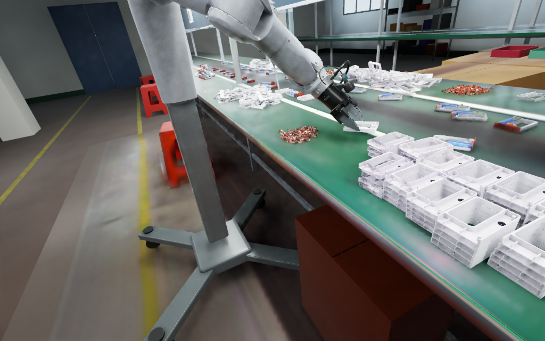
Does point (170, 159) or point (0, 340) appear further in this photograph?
point (170, 159)

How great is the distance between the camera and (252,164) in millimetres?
2241

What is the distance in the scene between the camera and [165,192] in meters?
2.146

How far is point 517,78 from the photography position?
1.398 metres

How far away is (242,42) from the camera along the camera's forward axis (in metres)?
0.588

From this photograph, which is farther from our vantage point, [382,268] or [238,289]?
[238,289]

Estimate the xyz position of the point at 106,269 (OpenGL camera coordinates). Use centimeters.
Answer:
(-93.5, -55.7, -146.8)

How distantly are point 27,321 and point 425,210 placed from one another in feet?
5.733

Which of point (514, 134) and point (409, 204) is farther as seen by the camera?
point (514, 134)

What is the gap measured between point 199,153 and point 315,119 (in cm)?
48.5

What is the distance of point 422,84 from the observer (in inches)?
51.01

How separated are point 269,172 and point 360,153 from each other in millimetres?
1201

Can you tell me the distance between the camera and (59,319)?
1223 millimetres

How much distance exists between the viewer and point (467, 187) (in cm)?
48.6

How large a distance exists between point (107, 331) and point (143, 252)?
46.3cm

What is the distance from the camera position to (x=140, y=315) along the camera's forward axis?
1.194 meters

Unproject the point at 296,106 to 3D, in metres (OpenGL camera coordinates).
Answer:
(0.112, 0.301, -1.230)

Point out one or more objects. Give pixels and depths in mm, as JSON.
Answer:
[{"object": "red blue grey assembly", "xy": [511, 126], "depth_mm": 752}]
